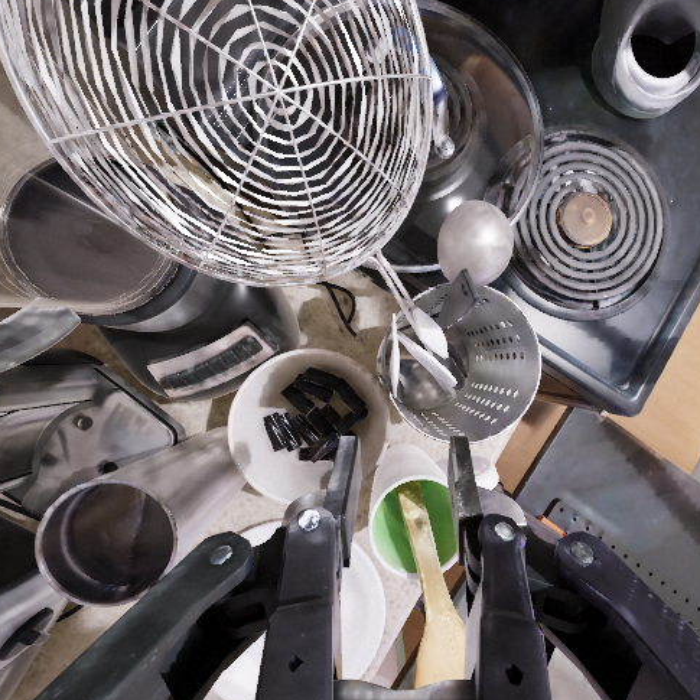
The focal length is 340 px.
how far away is the steel tumbler seen at x=113, y=562 from the camera in this shot
No need to be exact. 0.27 m
Straight-line distance, pixel x=631, y=575 to the white bowl seen at x=295, y=475? No need to be exact. 0.35 m
Say the depth of pixel x=653, y=501. No need to be exact. 0.44 m
Distance from pixel x=651, y=58 to pixel x=77, y=46? No need to be exact. 0.58 m
